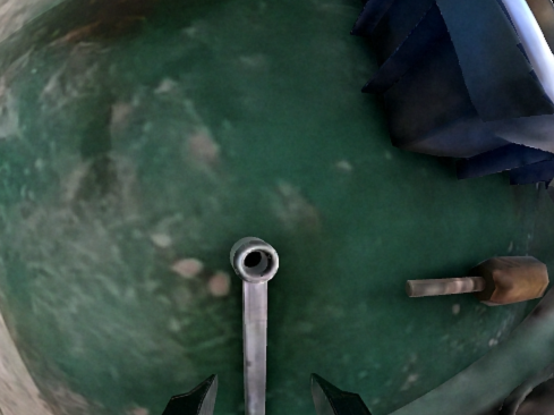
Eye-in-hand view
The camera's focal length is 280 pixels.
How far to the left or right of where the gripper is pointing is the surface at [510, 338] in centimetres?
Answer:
Looks like 17.9 cm right.
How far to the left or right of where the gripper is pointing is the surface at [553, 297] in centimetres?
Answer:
Looks like 23.1 cm right.
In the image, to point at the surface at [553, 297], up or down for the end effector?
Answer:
The answer is up.
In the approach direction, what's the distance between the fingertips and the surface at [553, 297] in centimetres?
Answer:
Roughly 0.5 cm.
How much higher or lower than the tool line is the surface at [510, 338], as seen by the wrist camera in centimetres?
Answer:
Moving 0.6 cm down aligns it.
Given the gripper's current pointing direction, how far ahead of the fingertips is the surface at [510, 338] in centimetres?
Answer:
1.1 cm.
